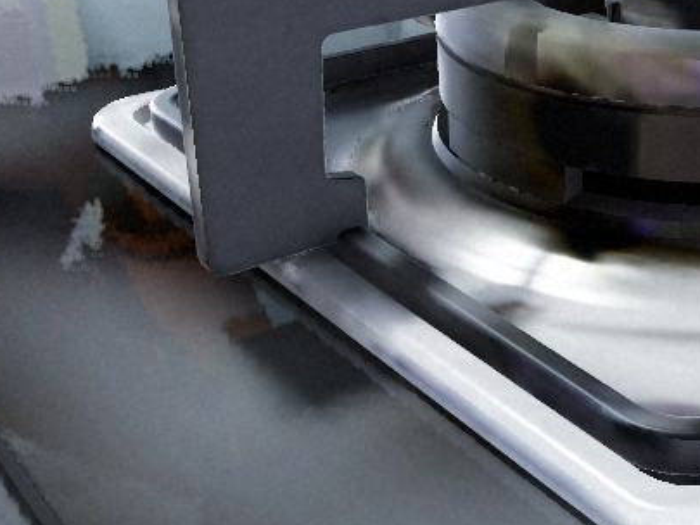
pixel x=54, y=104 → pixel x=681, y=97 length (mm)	173
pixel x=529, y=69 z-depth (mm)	227
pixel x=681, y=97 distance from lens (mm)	213
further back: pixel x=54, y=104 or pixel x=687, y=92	pixel x=54, y=104
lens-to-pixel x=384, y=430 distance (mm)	188
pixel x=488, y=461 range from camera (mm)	179
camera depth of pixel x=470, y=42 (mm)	240
